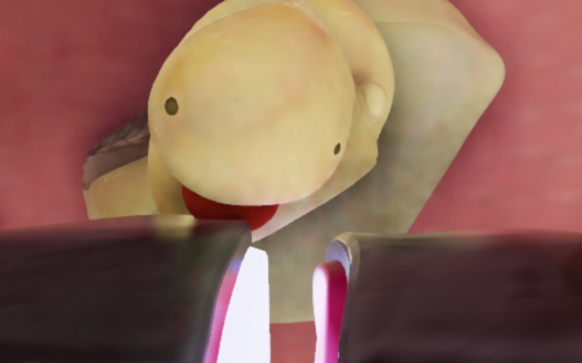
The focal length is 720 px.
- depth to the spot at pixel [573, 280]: 6.1 centimeters
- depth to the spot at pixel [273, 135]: 6.2 centimeters
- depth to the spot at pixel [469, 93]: 9.3 centimeters
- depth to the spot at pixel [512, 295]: 6.0 centimeters
